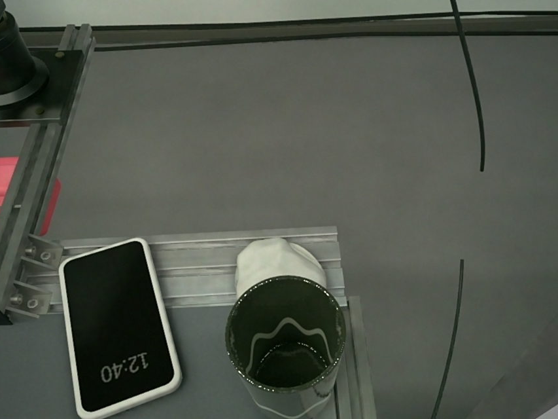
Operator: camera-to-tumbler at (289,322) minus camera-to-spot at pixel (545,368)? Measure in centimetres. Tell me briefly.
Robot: I'd say 34.3 centimetres.
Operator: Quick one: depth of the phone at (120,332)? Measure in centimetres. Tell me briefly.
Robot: 44.8 centimetres.
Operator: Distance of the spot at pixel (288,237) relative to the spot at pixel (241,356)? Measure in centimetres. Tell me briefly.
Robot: 16.2 centimetres
